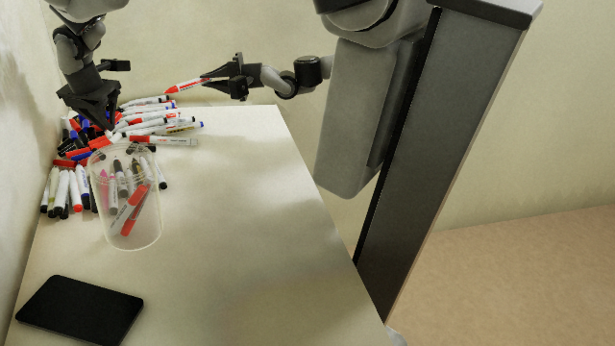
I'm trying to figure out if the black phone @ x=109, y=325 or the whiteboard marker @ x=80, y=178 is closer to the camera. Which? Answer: black phone
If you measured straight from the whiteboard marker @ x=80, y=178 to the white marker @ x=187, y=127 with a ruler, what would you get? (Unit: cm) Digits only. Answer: 28.9
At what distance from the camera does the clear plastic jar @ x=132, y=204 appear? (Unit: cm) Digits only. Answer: 63.1
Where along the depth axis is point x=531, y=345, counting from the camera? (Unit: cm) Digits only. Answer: 150.0
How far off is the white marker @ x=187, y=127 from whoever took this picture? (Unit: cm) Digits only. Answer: 100.6
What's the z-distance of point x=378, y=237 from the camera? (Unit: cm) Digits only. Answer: 73.9
